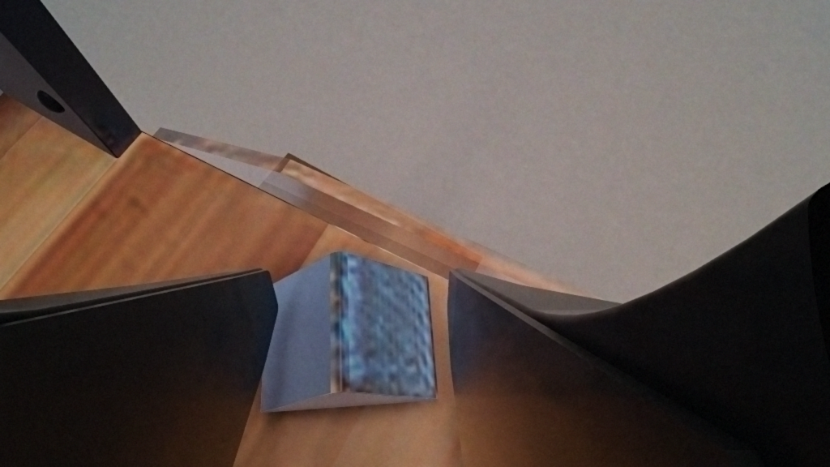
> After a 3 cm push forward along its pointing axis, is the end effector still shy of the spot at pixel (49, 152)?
yes
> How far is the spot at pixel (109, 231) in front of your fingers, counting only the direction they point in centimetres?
about 3.1 cm
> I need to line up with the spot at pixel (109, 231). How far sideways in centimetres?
left by 6.8 cm
